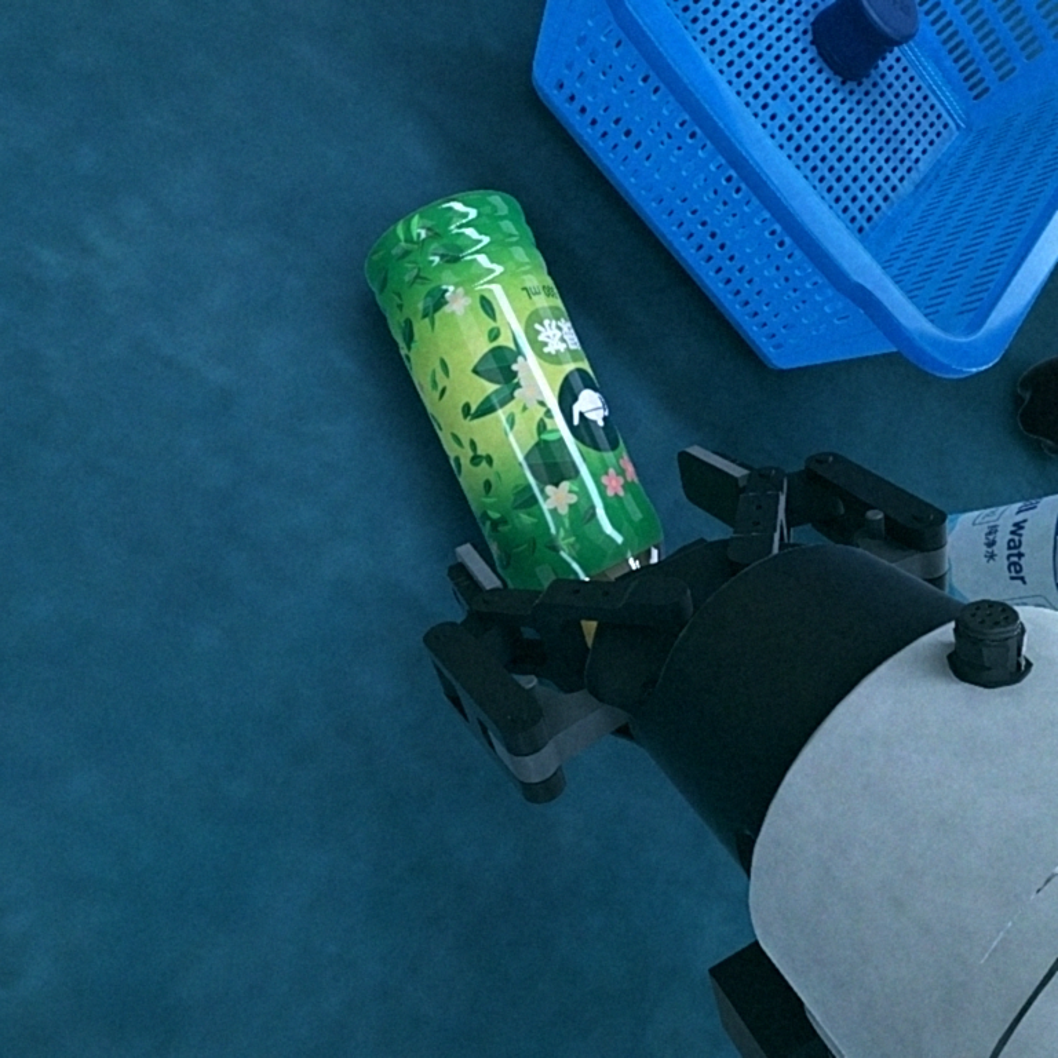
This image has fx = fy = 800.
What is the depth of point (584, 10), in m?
0.324
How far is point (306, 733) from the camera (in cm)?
29.1
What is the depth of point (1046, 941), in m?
0.097
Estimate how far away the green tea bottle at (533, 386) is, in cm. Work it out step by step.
Physical span ~ 6.2 cm
Opposite edges: (436, 430), (588, 363)
Apparent span = sqrt((588 - 436)**2 + (430 - 363)**2) = 166 px
Distance from the camera = focal length * physical span / apparent span = 800 * 6.2 / 166 = 29.9 cm
